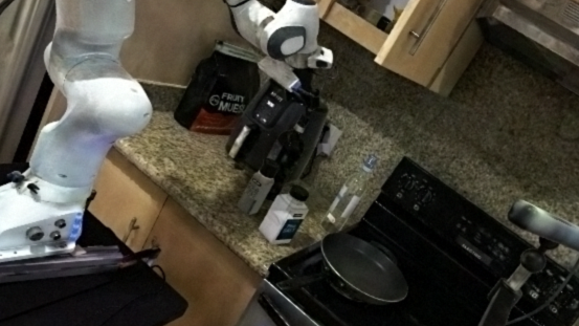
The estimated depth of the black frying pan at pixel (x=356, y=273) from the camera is one hundred sixteen centimetres.
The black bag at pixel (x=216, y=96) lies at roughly one hundred sixty-three centimetres from the camera.
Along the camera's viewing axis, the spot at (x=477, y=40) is one hundred twenty-nine centimetres out.
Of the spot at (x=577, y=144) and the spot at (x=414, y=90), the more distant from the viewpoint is the spot at (x=414, y=90).
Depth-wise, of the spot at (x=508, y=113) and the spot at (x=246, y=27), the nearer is the spot at (x=246, y=27).
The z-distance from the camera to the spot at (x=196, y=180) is one hundred thirty-six centimetres.
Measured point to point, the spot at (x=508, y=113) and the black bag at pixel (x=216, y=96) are one hundred three centimetres apart.
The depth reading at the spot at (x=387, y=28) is one hundred forty-two centimetres.
